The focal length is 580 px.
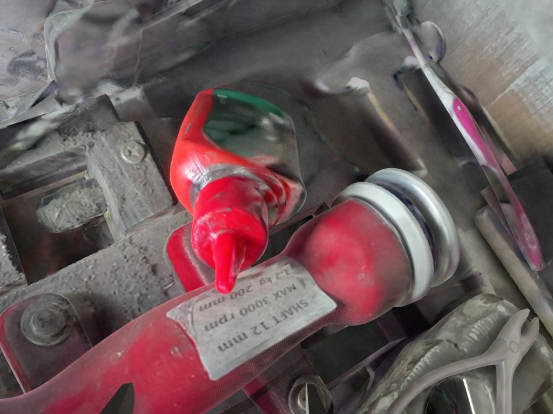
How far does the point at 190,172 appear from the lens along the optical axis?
0.227 m

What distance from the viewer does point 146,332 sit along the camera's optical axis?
0.618 feet

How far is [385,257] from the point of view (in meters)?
0.217

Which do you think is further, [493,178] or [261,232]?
[493,178]

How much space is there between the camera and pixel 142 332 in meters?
0.189

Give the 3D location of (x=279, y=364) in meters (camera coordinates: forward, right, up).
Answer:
(0.231, 0.001, -0.063)

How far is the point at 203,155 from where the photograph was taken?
8.90 inches

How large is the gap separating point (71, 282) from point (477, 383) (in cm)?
17.0

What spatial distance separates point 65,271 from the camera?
0.757 ft

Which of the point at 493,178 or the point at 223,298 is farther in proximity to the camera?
the point at 493,178

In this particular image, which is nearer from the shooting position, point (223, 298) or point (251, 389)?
point (223, 298)

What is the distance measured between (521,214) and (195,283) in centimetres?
17.6

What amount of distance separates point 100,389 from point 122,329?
2.3 centimetres

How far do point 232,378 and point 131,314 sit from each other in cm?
5.9

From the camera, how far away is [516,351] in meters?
0.235

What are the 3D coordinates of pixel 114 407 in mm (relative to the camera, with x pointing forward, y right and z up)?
(122, -34, -42)

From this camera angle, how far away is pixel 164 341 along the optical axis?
0.609 ft
